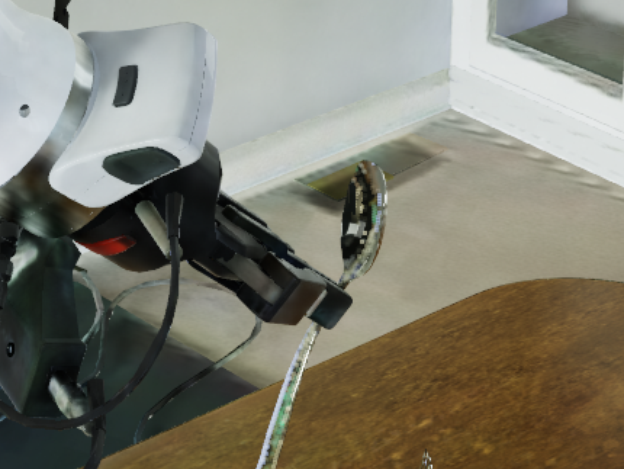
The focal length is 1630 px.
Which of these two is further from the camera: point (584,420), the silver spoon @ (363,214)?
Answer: point (584,420)
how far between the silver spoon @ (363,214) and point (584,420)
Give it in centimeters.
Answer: 39.8
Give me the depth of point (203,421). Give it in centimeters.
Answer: 121.3
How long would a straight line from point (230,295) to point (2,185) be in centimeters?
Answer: 215.4
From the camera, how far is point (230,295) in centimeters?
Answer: 286.4
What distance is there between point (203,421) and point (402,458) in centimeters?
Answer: 15.1
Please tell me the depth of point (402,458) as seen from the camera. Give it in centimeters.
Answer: 117.0
